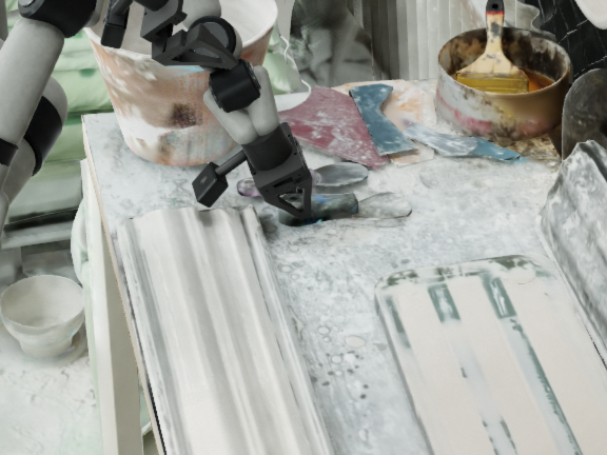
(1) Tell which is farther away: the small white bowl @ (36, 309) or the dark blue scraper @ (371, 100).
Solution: the small white bowl
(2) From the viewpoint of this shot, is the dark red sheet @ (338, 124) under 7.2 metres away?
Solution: yes
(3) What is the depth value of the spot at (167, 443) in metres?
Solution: 2.52 metres
